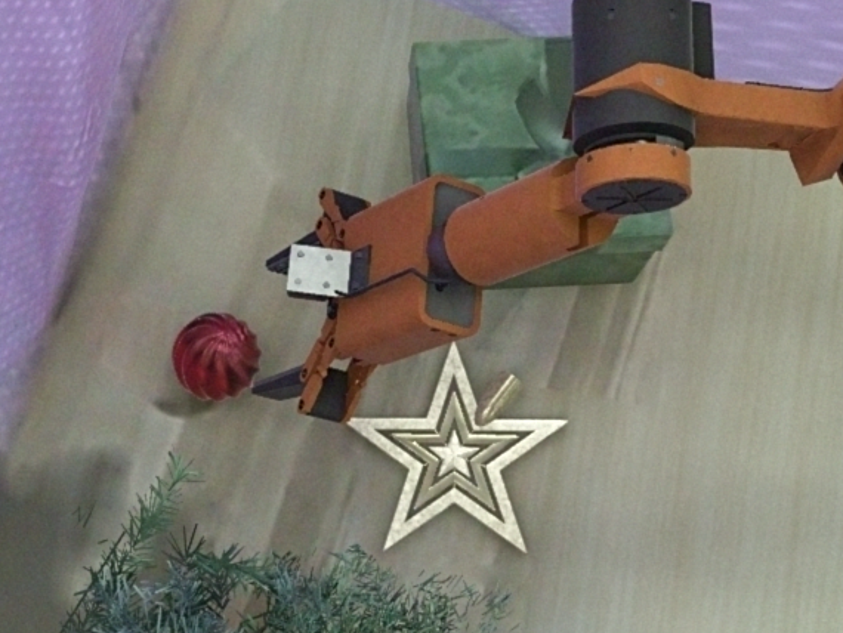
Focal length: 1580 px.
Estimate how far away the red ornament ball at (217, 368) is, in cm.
105.3
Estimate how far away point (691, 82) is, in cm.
70.1
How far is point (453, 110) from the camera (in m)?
1.010
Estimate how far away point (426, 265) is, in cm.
82.3
